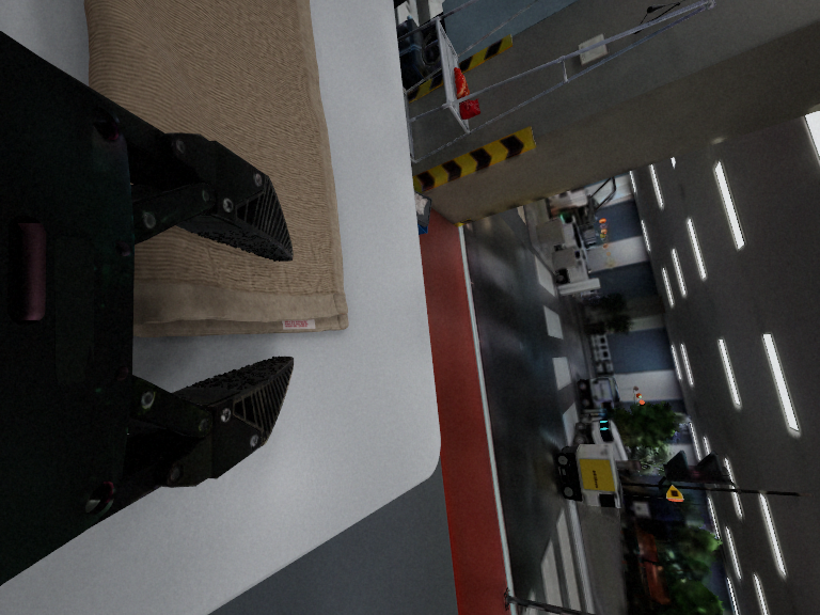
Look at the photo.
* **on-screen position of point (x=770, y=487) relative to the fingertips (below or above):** below
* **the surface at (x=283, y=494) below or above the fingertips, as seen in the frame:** below
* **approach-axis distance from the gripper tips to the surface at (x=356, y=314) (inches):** 4.4
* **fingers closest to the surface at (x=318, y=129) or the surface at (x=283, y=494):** surface at (x=283, y=494)
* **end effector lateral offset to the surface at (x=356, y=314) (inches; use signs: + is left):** -0.4
